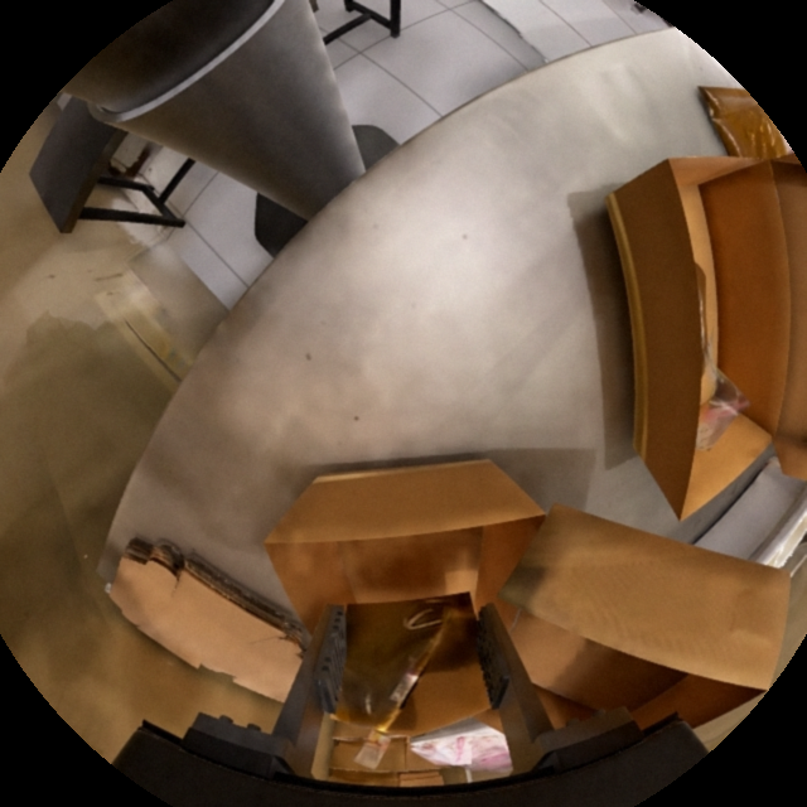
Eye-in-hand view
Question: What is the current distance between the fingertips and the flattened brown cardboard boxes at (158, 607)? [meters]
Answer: 0.242 meters

